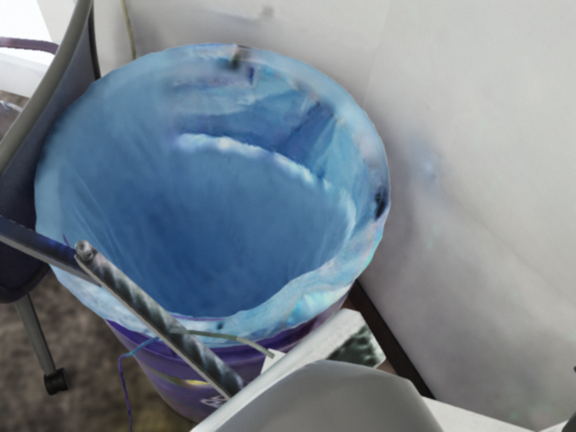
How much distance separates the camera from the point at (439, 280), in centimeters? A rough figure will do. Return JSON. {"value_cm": 114}
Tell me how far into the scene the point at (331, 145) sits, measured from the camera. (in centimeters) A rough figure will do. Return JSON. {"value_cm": 97}
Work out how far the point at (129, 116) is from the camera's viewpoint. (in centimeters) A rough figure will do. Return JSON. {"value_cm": 95}
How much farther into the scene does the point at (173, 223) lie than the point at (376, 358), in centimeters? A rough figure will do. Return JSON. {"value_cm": 80}
